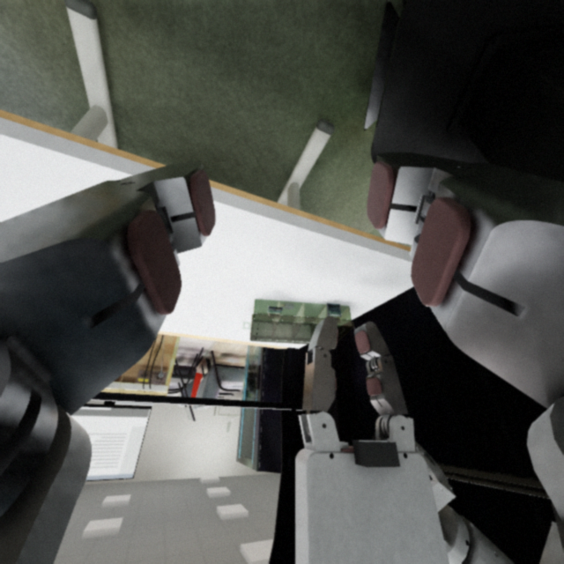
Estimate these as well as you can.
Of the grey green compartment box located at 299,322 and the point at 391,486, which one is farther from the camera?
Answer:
the grey green compartment box located at 299,322
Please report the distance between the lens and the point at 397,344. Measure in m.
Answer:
1.424 meters
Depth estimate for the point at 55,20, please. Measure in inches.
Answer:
24.7 inches
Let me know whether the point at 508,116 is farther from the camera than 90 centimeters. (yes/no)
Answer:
no
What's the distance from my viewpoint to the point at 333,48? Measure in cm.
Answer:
66.4 centimeters
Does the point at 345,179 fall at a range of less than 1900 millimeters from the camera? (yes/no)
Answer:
yes
